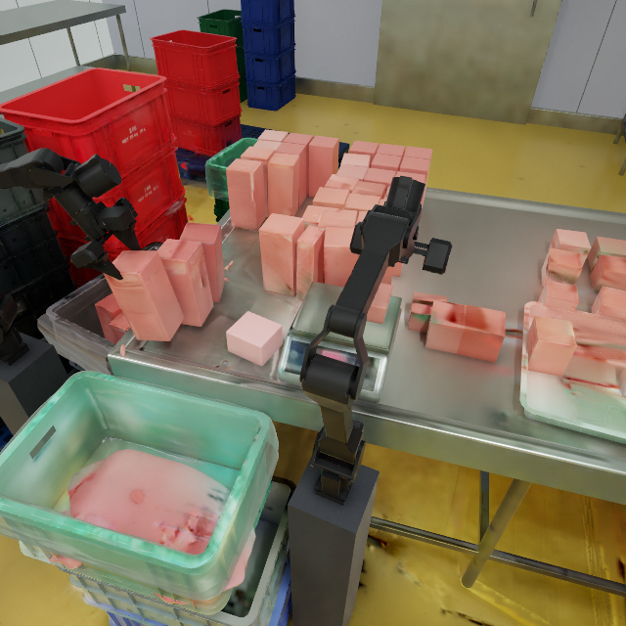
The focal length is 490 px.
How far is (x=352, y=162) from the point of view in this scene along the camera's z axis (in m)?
1.556

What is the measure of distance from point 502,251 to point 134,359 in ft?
3.700

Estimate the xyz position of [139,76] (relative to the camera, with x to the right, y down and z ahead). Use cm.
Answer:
(-67.5, -91.8, 189.4)

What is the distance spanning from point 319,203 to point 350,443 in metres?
0.748

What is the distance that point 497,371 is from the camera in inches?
45.19

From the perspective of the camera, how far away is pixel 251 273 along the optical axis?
4.695 ft

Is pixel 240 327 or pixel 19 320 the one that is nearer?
pixel 240 327

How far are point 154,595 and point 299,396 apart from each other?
0.524 m

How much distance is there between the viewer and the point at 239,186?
5.002ft

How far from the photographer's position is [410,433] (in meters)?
1.024

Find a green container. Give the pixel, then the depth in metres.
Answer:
(58, 443), 1.156 metres

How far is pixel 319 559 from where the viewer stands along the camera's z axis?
3.393ft

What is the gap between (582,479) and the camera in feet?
3.179

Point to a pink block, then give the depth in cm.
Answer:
(156, 307), 108.4 cm

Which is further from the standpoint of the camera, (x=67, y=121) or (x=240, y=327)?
(x=67, y=121)

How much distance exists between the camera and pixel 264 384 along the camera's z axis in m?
1.083

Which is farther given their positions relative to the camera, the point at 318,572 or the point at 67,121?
the point at 67,121

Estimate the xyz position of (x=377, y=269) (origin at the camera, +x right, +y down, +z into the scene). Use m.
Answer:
(0.092, -0.062, 0.698)

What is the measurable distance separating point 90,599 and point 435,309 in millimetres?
1157
